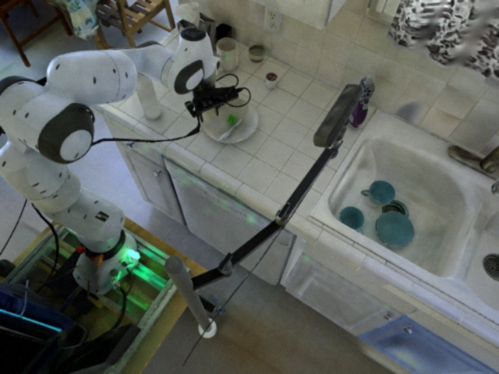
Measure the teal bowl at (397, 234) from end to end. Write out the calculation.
True size ≈ 13.7 cm
Edges: (394, 211), (394, 246)
Apparent size = 246 - 211 = 35 px
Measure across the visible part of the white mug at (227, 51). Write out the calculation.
True size ≈ 12.9 cm
Edges: (227, 37), (227, 70)
Apparent size = 70 - 37 = 33 px
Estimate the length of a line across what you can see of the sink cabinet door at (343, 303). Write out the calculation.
True size ≈ 40.8 cm
Edges: (293, 272), (380, 325)
Apparent size = √((380 - 293)² + (325 - 272)²) = 102 px
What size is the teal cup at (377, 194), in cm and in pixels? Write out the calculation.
True size ≈ 10.8 cm
Edges: (370, 202), (389, 183)
Apparent size = √((389 - 370)² + (202 - 183)²) = 27 px
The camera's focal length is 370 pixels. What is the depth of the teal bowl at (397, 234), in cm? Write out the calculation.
Distance from the camera = focal length · true size / apparent size = 370 · 13.7 / 35 = 144.8 cm
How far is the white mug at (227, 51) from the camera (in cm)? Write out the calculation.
Distance from the camera = focal length · true size / apparent size = 370 · 12.9 / 33 = 144.6 cm
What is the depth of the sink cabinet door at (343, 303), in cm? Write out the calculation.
Distance from the camera = focal length · true size / apparent size = 370 · 40.8 / 102 = 148.0 cm
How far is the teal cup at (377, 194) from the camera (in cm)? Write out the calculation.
Distance from the camera = focal length · true size / apparent size = 370 · 10.8 / 27 = 148.0 cm
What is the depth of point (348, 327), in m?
1.803
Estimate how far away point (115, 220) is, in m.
0.942
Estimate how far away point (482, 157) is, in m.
1.362
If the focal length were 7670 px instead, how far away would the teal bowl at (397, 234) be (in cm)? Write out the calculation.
Distance from the camera = focal length · true size / apparent size = 7670 · 13.7 / 35 = 3002.3 cm
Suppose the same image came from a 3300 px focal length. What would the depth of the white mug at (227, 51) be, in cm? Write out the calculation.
Distance from the camera = focal length · true size / apparent size = 3300 · 12.9 / 33 = 1290.0 cm
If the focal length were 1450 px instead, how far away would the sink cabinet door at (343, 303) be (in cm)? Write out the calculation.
Distance from the camera = focal length · true size / apparent size = 1450 · 40.8 / 102 = 580.0 cm
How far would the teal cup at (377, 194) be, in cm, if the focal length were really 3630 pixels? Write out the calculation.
Distance from the camera = focal length · true size / apparent size = 3630 · 10.8 / 27 = 1452.0 cm
